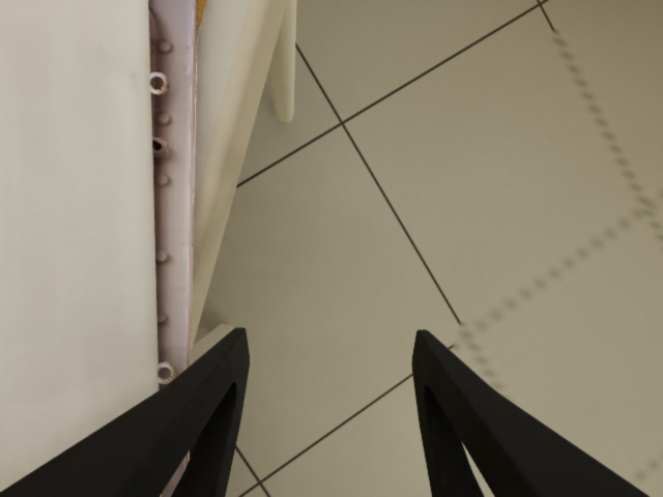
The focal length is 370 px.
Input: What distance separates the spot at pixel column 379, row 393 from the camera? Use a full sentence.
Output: In camera coordinates, the spot at pixel column 379, row 393 has a depth of 87.8 cm.
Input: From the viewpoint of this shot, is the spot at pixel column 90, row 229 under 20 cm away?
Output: yes
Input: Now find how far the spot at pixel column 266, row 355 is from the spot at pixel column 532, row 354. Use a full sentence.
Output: The direct distance between the spot at pixel column 532, row 354 and the spot at pixel column 266, row 355 works out to 66.9 cm.
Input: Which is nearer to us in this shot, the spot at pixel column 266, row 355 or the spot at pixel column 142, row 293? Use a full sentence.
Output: Between the spot at pixel column 266, row 355 and the spot at pixel column 142, row 293, the one that comes first in depth is the spot at pixel column 142, row 293.
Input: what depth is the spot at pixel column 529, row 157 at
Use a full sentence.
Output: Relative to the camera, the spot at pixel column 529, row 157 sits at a depth of 92.4 cm.
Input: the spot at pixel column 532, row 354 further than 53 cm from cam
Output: yes
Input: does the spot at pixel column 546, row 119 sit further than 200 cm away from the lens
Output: no
